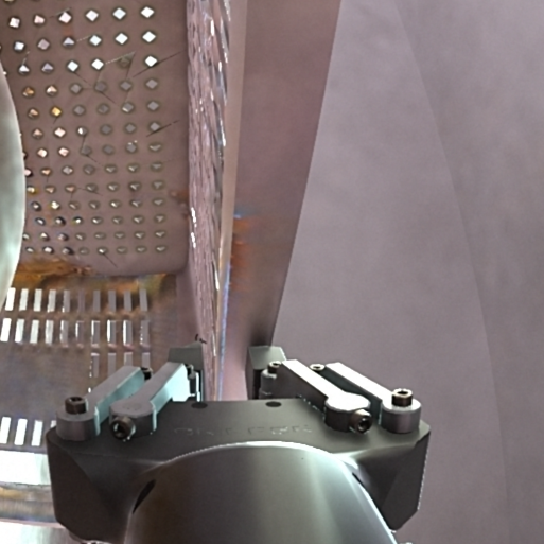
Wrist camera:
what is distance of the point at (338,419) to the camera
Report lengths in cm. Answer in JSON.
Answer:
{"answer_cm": 12.2}
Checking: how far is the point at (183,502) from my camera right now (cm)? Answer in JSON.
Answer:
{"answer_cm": 7.6}
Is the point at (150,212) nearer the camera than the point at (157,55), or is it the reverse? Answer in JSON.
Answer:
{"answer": "point at (157,55)"}
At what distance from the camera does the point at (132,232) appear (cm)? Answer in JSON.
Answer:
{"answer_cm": 50.9}
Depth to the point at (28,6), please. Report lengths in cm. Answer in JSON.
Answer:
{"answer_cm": 31.1}
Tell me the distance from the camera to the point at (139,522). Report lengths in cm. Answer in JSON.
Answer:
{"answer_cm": 8.0}
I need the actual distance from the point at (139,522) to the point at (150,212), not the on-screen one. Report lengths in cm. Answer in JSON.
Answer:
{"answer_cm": 43.6}
